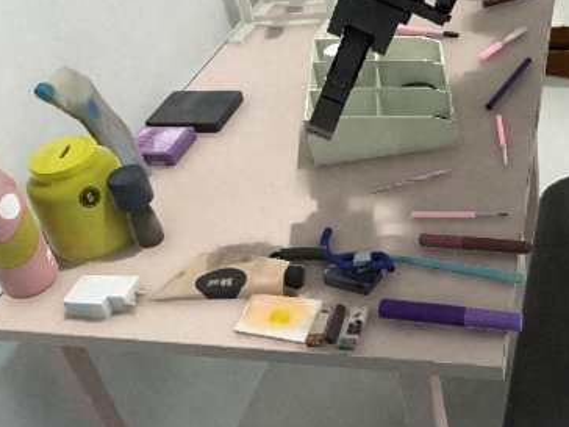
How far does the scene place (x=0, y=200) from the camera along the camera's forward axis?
0.782 meters

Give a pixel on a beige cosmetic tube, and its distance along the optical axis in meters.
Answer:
(229, 269), 0.777 meters

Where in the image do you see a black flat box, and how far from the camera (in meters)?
(207,107), 1.077 meters

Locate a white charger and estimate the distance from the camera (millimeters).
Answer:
(85, 296), 792 millimeters

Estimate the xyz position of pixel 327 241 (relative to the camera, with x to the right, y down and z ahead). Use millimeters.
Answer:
(43, 28, 795)

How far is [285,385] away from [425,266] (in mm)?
797

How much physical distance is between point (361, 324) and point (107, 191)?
1.040ft

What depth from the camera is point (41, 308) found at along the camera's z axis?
32.55 inches

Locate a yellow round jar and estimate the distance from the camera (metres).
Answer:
[63, 165], 0.826 metres

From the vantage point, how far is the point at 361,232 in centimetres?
80.7

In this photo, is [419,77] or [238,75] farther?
[238,75]

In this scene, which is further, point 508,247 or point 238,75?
point 238,75

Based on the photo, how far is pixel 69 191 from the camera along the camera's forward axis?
823 millimetres

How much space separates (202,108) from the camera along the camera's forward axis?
1076 mm

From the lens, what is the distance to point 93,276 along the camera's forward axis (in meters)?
0.817

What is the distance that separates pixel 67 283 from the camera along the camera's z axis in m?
0.851

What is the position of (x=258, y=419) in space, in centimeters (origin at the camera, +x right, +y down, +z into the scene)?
(-4.5, 36.7, 142.7)

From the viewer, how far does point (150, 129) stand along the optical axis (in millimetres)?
1052

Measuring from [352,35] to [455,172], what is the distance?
24.7 cm

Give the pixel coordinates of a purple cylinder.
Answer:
[404,313]

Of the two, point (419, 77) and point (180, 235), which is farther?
point (419, 77)

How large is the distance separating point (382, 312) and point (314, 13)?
0.711 meters
